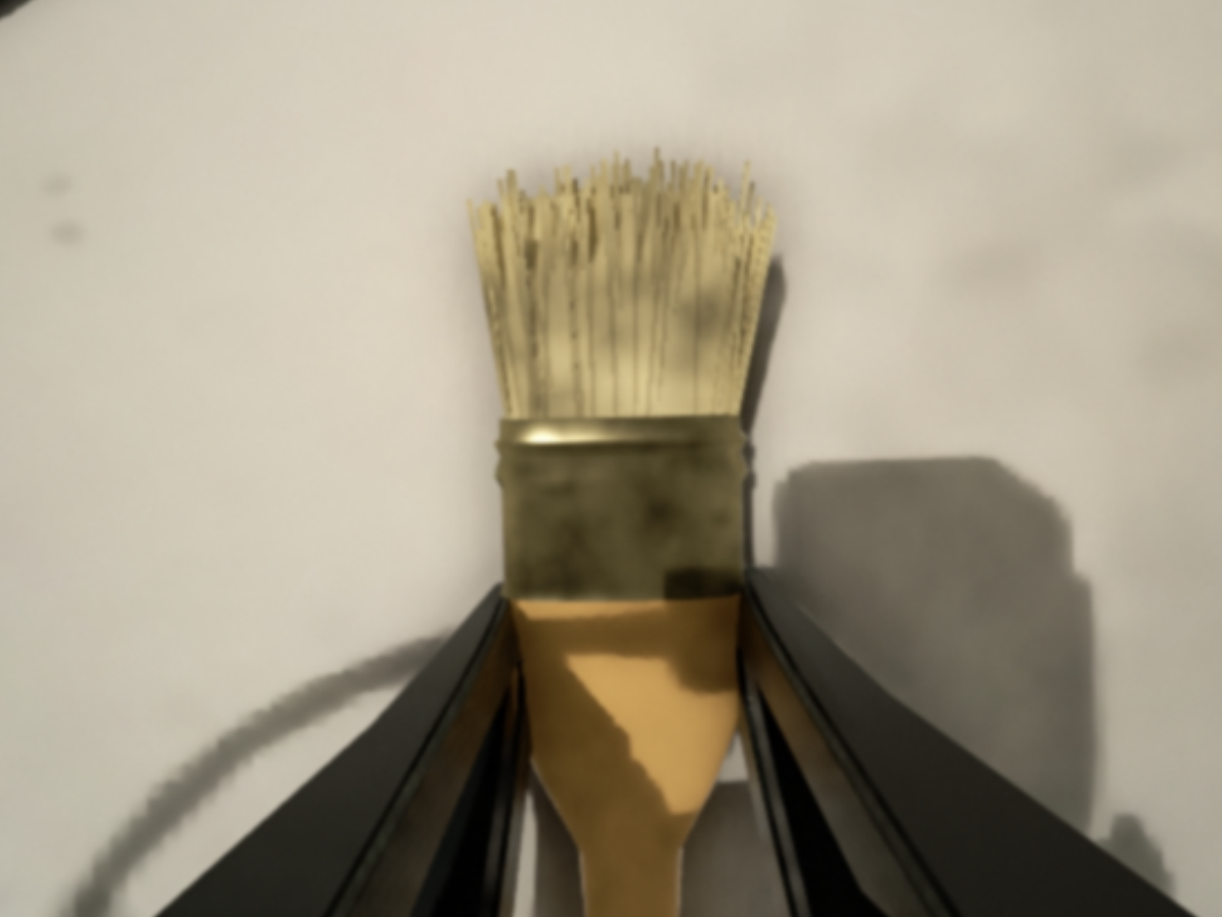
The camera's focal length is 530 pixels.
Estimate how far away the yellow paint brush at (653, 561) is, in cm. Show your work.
Real size ≈ 11.0 cm
Endpoints: (616, 152), (681, 856)
Size in the image = √((681 − 616)² + (856 − 152)²) = 707 px
Depth = focal length × real size ÷ size in the image = 530 × 11.0 ÷ 707 = 8.2 cm
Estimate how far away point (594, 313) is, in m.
0.08
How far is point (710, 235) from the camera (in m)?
0.08
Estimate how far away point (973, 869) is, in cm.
3.7
